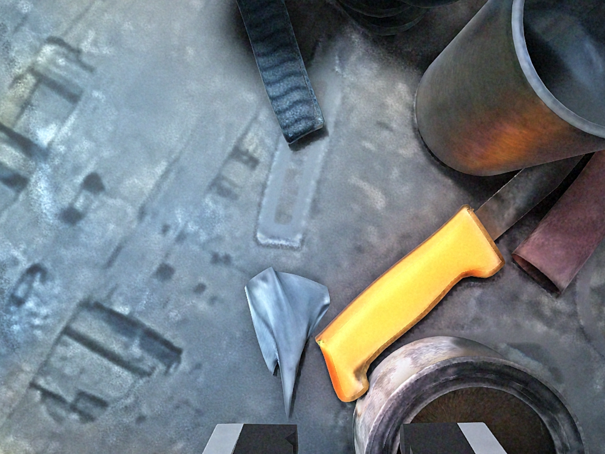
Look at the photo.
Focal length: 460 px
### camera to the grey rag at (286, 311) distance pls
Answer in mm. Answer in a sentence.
Along the camera's viewing axis, the grey rag at (286, 311) is 244mm out.

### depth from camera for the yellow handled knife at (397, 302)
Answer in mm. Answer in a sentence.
The yellow handled knife at (397, 302) lies at roughly 244mm from the camera.

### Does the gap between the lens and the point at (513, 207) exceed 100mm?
yes

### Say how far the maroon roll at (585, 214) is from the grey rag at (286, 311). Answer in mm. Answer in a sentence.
Going straight from the maroon roll at (585, 214) to the grey rag at (286, 311) covers 169mm.

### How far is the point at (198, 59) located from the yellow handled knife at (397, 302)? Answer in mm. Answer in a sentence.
The yellow handled knife at (397, 302) lies at a distance from the point at (198, 59) of about 173mm.

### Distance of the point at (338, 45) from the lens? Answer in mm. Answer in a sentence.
In this image, the depth of the point at (338, 45) is roughly 260mm.

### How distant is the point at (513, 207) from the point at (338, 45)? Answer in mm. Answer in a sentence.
Measured in 3D, the distance from the point at (338, 45) to the point at (513, 207) is 133mm.

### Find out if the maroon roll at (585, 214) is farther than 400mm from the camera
no

